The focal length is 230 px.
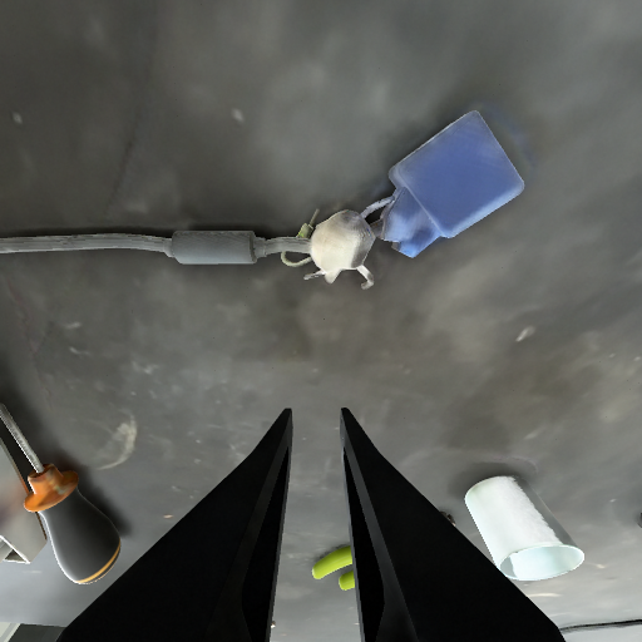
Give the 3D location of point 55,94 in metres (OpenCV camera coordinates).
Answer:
(-0.092, -0.078, 0.081)

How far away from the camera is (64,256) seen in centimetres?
10.5

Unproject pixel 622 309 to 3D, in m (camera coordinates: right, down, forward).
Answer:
(0.155, -0.006, 0.120)

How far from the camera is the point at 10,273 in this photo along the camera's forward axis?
108 mm

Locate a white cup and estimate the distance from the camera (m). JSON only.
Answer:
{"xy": [504, 510], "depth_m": 0.163}

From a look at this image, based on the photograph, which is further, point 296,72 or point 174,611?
point 296,72

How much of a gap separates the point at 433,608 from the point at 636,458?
268 millimetres

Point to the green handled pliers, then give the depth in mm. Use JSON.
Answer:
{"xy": [341, 554], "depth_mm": 221}

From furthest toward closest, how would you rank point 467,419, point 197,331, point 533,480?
1. point 533,480
2. point 467,419
3. point 197,331

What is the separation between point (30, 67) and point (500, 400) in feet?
0.847

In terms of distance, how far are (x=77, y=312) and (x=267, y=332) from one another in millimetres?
95

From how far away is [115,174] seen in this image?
0.091 metres

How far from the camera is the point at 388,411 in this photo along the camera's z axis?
0.491 feet

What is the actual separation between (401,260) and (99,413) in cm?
20.0

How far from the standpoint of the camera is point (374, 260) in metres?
0.107

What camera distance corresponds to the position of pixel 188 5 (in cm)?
7.2

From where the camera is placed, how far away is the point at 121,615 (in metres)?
0.032

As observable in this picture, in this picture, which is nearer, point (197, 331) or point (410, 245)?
point (410, 245)

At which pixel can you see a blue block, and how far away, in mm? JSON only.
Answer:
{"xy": [460, 192], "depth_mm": 81}

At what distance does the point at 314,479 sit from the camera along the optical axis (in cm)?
18.0
